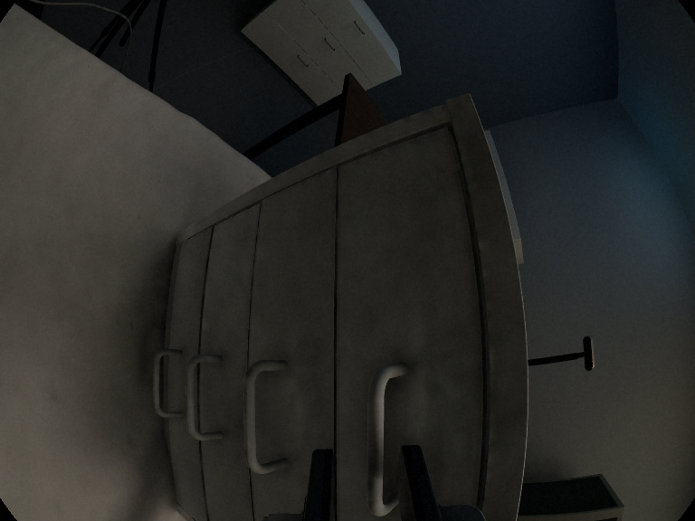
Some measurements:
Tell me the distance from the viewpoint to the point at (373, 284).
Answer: around 5.8 in
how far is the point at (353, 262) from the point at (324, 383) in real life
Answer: around 2.7 in
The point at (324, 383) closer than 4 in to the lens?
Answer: no
